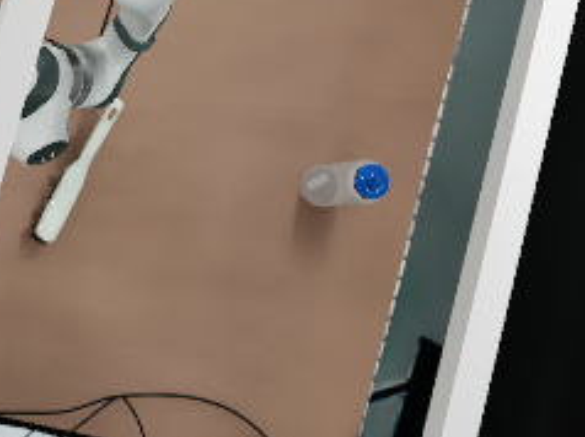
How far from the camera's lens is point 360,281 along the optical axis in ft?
9.16

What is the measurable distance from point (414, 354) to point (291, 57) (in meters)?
1.14

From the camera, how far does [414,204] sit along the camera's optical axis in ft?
9.31

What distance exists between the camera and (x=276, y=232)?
8.958 ft

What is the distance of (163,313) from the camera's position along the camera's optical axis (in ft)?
8.69

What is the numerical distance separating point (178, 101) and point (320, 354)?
1.776 feet

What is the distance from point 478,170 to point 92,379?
4.746 ft

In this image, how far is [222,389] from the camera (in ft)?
8.82

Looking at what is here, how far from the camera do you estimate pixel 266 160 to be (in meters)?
2.73

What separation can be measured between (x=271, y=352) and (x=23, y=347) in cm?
46.0

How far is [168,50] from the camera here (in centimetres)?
265.6

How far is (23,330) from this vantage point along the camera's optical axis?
100.50 inches

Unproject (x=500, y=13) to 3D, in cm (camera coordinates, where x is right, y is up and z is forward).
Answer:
(53.1, 52.4, 375.0)

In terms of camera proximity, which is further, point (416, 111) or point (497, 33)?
point (497, 33)

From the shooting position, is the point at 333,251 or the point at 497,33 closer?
the point at 333,251

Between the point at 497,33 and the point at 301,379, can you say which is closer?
the point at 301,379

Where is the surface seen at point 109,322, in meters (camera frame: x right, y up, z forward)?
(-0.323, -0.184, 2.610)

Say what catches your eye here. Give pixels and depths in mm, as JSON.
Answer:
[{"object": "white brush", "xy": [70, 190], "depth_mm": 2527}, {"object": "clear water bottle", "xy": [325, 177], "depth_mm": 2641}]
